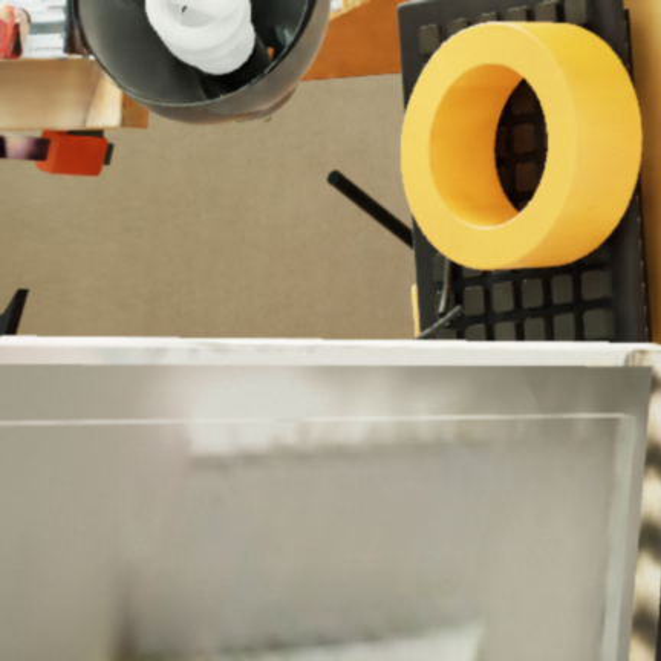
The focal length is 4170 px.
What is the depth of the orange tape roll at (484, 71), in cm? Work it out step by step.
Physical span ≈ 11.6 cm
Edge pixels: (520, 23), (520, 267)
Span in the image = 267 − 23 = 244 px
Depth = focal length × physical span ÷ span in the image = 4170 × 11.6 ÷ 244 = 198.2 cm
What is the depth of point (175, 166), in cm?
374.7
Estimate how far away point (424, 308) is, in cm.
208.6
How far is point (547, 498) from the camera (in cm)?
182.0
